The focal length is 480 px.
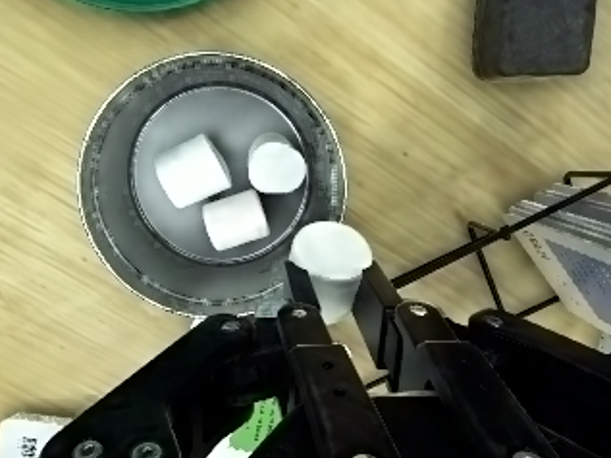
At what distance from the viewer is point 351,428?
0.081m

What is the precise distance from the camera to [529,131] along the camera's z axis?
302 millimetres

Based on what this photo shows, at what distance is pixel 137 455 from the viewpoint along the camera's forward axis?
0.077m

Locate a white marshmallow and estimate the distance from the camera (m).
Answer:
(322, 249), 0.167 m

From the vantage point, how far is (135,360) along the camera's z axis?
11.86 inches

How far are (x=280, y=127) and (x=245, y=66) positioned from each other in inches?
2.33

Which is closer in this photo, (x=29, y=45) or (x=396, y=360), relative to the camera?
(x=396, y=360)

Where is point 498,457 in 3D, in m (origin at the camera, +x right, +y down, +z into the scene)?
(0.030, 0.036, 0.077)

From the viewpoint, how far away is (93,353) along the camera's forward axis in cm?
29.7

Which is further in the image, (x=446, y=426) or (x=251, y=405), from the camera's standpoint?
(x=251, y=405)

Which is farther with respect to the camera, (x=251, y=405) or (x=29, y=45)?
(x=29, y=45)

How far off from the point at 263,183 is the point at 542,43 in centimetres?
16.2

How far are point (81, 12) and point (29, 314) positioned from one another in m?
0.182

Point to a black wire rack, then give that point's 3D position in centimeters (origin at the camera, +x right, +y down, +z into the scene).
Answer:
[473, 247], at (8.4, 1.0, 25.5)

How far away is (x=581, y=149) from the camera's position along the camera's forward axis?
1.011 feet

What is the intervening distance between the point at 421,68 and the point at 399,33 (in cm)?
2.3

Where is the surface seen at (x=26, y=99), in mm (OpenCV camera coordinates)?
(-159, -73, 260)

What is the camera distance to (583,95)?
0.301 meters

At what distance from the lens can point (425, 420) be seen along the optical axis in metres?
0.093
